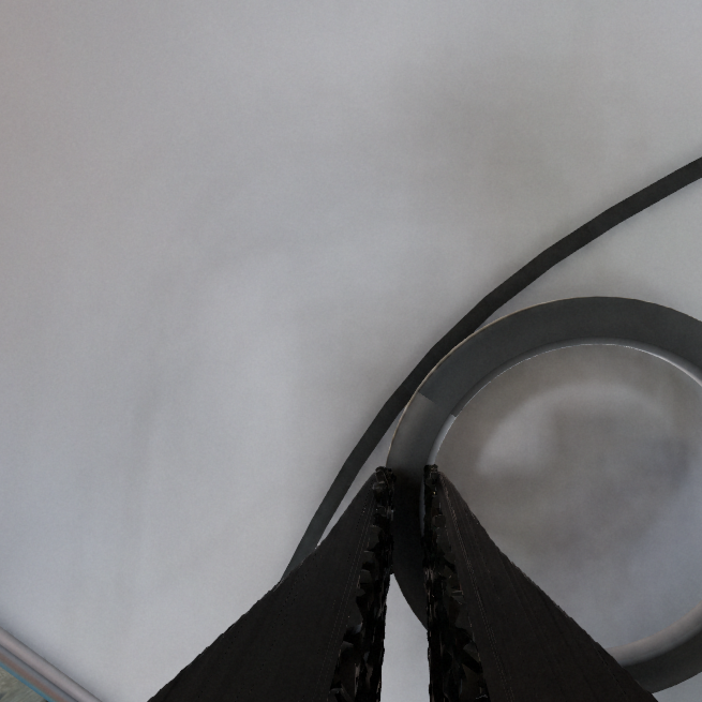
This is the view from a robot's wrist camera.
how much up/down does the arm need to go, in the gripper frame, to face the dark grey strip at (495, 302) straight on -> up 32 mm
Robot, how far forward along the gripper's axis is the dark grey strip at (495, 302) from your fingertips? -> 43 mm
